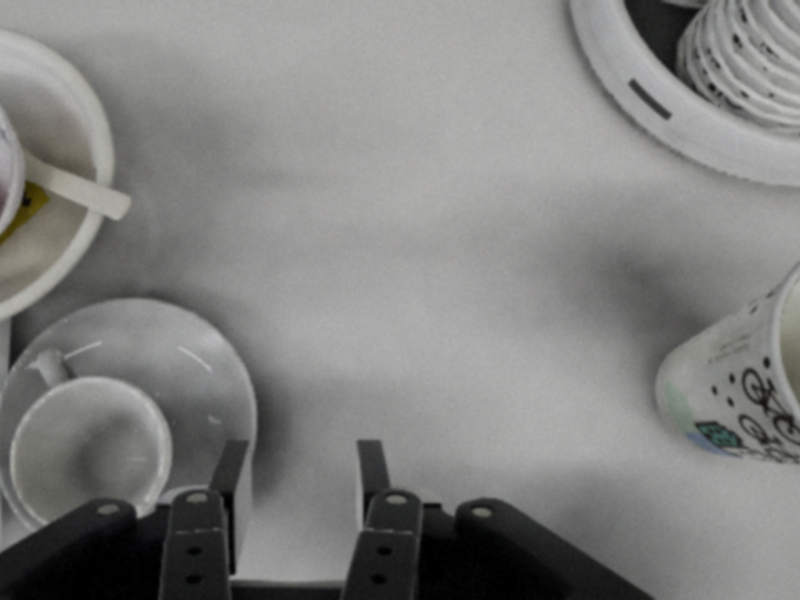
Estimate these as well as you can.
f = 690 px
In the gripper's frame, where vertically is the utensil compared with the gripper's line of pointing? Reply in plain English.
Go 2.9 in up.
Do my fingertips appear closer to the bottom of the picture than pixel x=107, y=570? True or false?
False.
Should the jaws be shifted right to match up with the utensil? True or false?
false
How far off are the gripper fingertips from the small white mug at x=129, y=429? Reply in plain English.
5.9 in, roughly.
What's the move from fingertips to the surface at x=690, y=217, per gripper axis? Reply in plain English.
Approximately 8.1 in to the right, 2.6 in up and 7.2 in forward.
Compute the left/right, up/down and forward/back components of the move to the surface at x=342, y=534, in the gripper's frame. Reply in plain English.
The hand-frame displacement from the fingertips to the surface at x=342, y=534 is 0.6 in to the right, 3.2 in down and 4.4 in forward.
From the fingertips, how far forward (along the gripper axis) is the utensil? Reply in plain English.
Something like 3.9 in.
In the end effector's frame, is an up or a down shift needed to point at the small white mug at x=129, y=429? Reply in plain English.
In the gripper's frame, the vertical direction toward the small white mug at x=129, y=429 is down.
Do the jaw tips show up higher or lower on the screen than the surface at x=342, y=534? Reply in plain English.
In the frame, the jaw tips appear higher than the surface at x=342, y=534.
